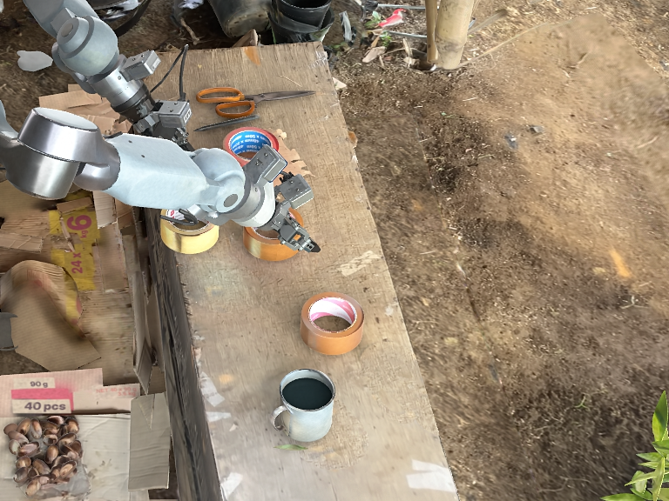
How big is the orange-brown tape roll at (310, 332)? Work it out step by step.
Physical size ≈ 10.3 cm
Edges: (300, 323), (363, 323)
Size in pixels = 363 - 300 = 63 px
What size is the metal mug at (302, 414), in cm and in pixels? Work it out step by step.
Physical size ≈ 11.5 cm
Edges: (295, 440), (316, 369)
Size in pixels = sqrt((316 - 295)^2 + (440 - 369)^2) = 74 px
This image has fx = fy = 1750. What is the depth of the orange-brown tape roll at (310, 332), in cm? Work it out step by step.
Depth = focal length * physical size / size in pixels = 1750 * 10.3 / 63 = 286.1 cm
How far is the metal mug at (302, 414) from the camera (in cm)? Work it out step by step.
Depth = focal length * physical size / size in pixels = 1750 * 11.5 / 74 = 272.0 cm
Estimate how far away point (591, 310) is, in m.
3.35
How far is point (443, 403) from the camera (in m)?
3.17
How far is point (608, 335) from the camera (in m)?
3.30
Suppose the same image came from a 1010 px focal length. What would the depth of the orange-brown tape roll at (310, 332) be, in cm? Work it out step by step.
Depth = focal length * physical size / size in pixels = 1010 * 10.3 / 63 = 165.1 cm
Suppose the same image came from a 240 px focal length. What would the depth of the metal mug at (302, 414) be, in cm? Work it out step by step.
Depth = focal length * physical size / size in pixels = 240 * 11.5 / 74 = 37.3 cm
